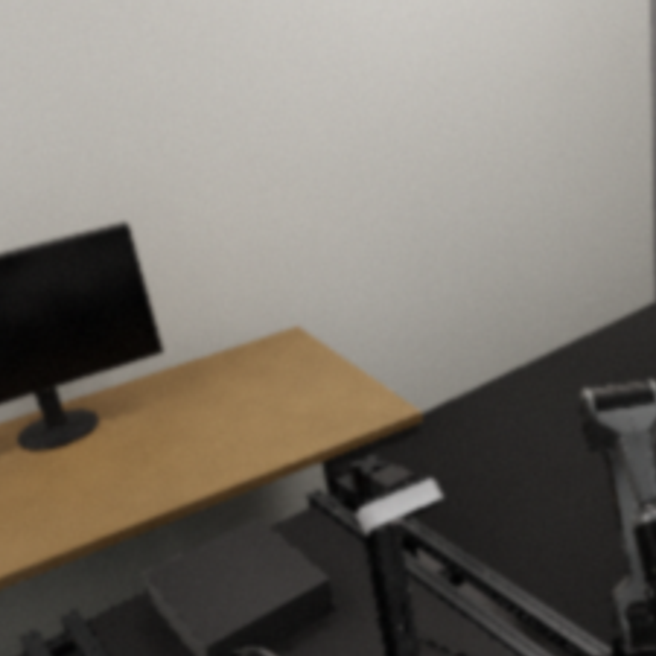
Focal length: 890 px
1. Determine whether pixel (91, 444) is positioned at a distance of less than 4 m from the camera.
yep
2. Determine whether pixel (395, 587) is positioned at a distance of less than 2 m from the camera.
yep
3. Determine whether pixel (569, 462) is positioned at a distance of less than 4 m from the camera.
yep
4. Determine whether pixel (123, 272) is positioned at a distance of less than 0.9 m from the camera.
nope
